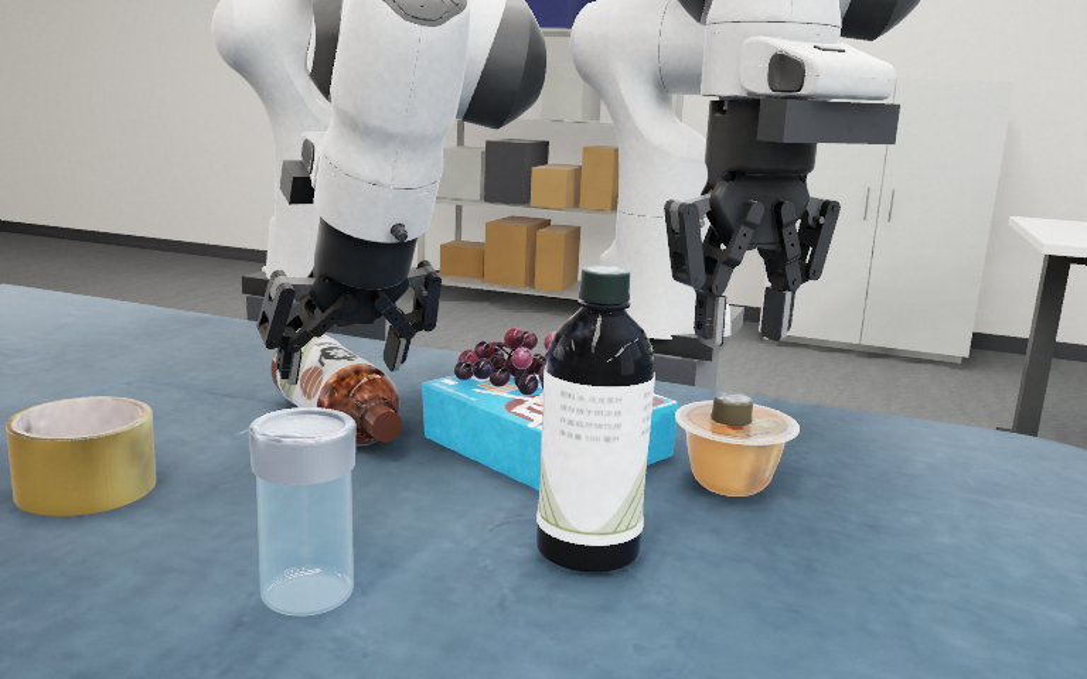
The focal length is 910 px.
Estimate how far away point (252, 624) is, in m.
0.493
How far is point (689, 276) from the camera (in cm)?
61.9
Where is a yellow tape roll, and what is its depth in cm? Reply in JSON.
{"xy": [99, 468], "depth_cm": 60.6}
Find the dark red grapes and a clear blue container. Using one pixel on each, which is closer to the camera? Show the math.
Dark red grapes: pixel (483, 361), depth ≈ 74.7 cm
Clear blue container: pixel (310, 531), depth ≈ 48.8 cm
Compare the depths: 48.8 < 74.7
Closer to the camera: clear blue container
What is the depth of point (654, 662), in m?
0.476
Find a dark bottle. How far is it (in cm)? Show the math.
Pixel: (583, 447)
Edges: (588, 572), (603, 304)
Size in pixels = sqrt((603 - 588)^2 + (572 - 304)^2) = 268 px
Actual size ≈ 16.5 cm
Depth = focal length * actual size / size in pixels = 910 * 16.5 / 268 = 56.0 cm
